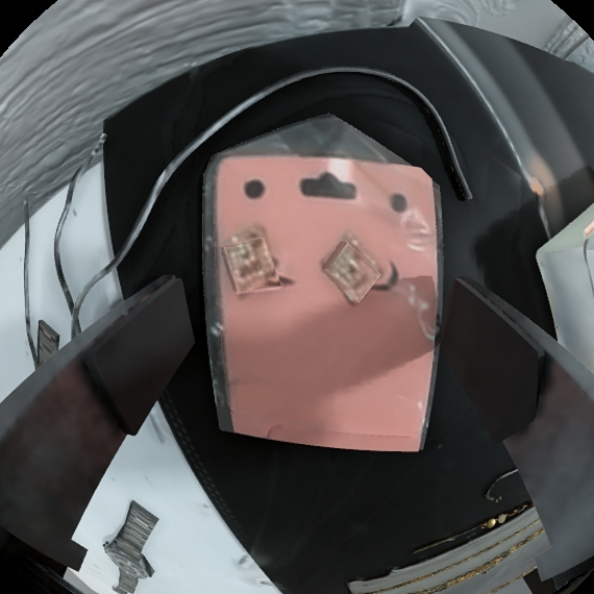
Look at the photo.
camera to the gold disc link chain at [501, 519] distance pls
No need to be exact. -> I'd say 9 cm.
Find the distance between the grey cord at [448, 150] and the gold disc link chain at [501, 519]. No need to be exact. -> About 19 cm apart.
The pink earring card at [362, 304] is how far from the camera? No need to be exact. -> It's roughly 8 cm from the lens.
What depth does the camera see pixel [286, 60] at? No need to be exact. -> 8 cm or so.
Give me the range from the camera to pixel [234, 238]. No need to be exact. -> That's 8 cm.
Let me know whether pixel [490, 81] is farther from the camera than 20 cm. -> no
